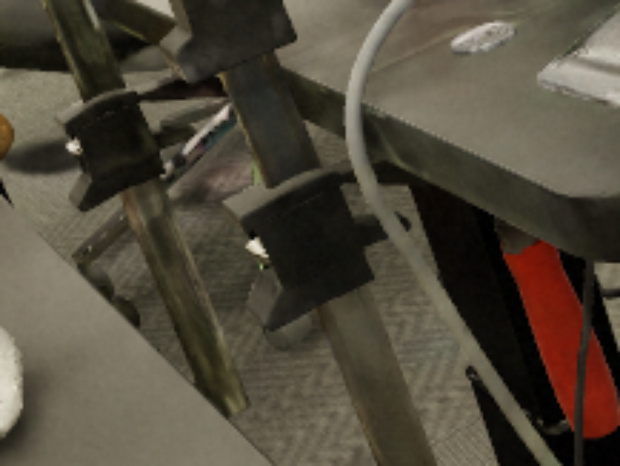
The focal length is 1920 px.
### Pixel (310, 64) vs pixel (475, 415): is the first one nearer the camera?
yes

### Which object lies further away from the lens, pixel (347, 447) or pixel (447, 41)?
pixel (347, 447)

### Is it pixel (310, 361) or pixel (4, 370) that's farther from the camera?
pixel (310, 361)

### Distance from pixel (310, 64) to pixel (447, 41)?
4.8 centimeters

### Estimate the distance that separates pixel (355, 112) and pixel (475, 415).
162.4 centimeters

### In this picture, how far from the camera is pixel (355, 112)?
54.9 centimeters

